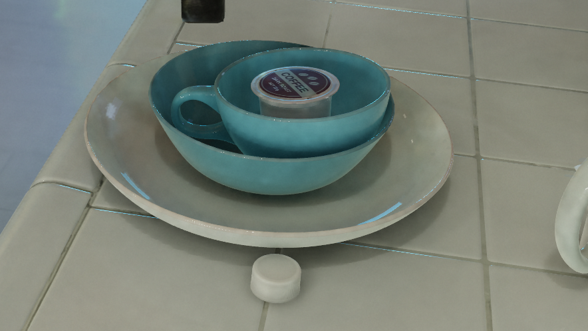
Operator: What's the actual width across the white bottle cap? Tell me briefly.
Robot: Approximately 2.5 cm.
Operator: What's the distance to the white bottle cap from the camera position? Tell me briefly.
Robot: 52.2 cm, roughly.
